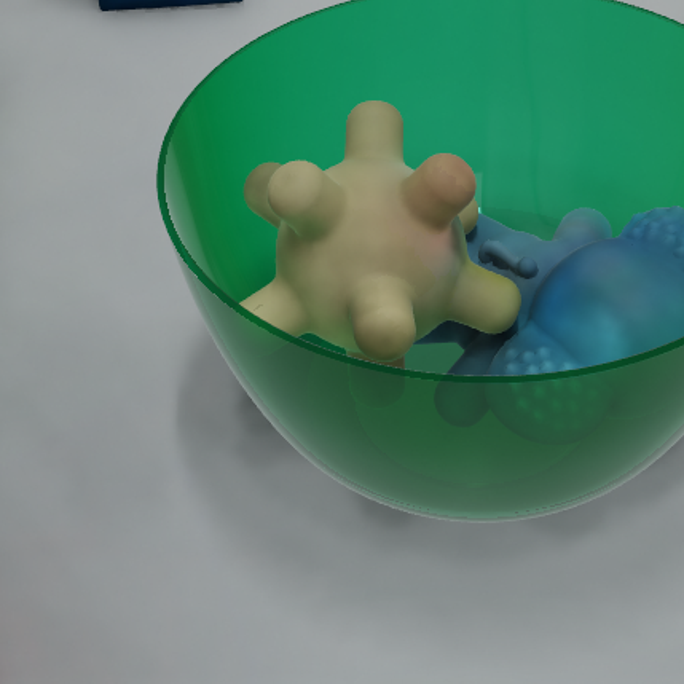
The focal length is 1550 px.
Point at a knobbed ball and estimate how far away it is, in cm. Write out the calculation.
Pixel: (359, 244)
Opposite edges: (274, 278), (475, 200)
Apparent size = sqrt((475 - 274)^2 + (278 - 200)^2) = 216 px
True size ≈ 5.4 cm
Distance = focal length * true size / apparent size = 1550 * 5.4 / 216 = 38.8 cm
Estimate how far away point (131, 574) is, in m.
0.374
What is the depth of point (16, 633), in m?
0.363
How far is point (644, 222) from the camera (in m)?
0.389
